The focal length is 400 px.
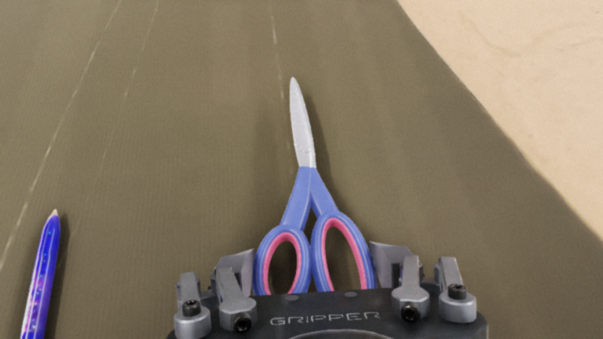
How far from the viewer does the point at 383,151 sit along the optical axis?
0.937ft

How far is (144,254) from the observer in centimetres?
24.8

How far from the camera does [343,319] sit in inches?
4.71

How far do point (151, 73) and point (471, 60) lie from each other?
267mm

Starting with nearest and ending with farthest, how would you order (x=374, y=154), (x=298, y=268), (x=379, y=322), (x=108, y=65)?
(x=379, y=322) → (x=298, y=268) → (x=374, y=154) → (x=108, y=65)

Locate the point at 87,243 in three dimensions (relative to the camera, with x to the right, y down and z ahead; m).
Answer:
(-0.134, 0.047, 0.252)

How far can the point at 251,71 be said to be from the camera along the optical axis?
0.33 meters

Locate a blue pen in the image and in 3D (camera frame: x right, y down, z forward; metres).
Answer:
(32, 320), at (-0.145, 0.082, 0.217)

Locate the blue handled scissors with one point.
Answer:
[308, 180]

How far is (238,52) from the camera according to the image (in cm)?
34.4

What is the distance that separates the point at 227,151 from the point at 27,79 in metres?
0.19

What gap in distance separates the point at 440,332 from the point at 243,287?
3.62 inches

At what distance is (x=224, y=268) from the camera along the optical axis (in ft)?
0.49

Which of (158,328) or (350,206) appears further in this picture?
(350,206)

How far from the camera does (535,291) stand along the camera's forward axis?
0.23 metres

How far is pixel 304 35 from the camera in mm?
354

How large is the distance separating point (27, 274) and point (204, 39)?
0.23 m

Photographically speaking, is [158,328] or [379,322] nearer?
[379,322]

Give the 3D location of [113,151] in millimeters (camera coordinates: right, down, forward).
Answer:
(-136, -13, 290)
